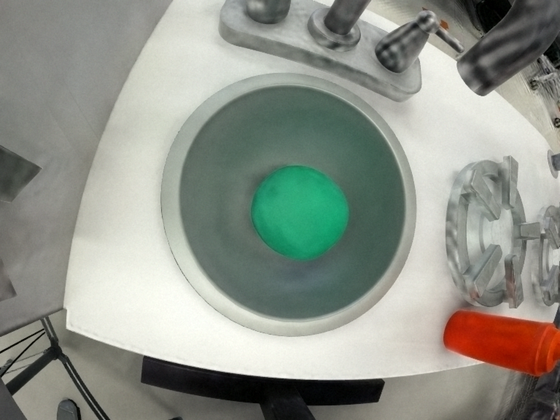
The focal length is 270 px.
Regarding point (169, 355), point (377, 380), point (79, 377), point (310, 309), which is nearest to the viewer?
point (169, 355)

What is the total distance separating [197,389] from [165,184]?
551 millimetres

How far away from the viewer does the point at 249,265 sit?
0.629 ft

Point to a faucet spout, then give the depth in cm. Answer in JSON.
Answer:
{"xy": [480, 74], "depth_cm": 7.7}

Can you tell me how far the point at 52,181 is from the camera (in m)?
0.096

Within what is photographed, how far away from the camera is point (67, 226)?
11.7 cm

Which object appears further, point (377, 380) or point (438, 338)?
point (377, 380)

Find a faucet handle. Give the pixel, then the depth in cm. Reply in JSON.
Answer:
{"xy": [402, 55], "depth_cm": 15.4}

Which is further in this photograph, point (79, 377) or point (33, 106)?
point (79, 377)

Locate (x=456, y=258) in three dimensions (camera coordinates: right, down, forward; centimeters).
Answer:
(13.1, 3.6, 17.3)

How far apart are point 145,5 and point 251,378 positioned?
64.2 cm

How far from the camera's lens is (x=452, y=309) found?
0.179 m

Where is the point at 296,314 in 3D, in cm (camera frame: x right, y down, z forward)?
(1.0, 6.2, 15.5)

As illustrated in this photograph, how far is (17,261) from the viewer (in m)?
0.075

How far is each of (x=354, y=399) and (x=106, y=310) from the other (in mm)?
684

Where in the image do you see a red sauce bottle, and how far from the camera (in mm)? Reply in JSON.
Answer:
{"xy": [462, 335], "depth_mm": 154}

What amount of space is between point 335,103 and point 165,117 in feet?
0.367

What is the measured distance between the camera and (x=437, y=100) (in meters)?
0.200

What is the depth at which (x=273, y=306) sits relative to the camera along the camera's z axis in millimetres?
161

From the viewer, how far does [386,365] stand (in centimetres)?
16.0
